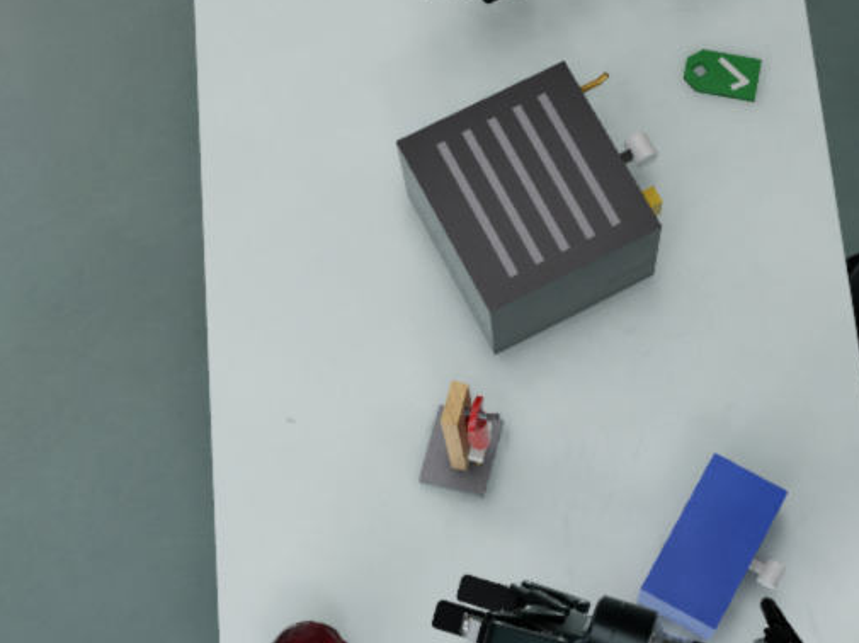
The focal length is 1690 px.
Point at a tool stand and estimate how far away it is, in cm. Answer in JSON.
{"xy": [443, 448], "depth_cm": 152.5}
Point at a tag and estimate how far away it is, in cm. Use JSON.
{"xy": [730, 73], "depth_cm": 164.5}
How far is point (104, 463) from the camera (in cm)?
227.6
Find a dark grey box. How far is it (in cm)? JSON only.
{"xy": [524, 176], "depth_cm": 148.1}
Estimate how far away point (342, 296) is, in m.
1.579
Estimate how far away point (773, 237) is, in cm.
160.3
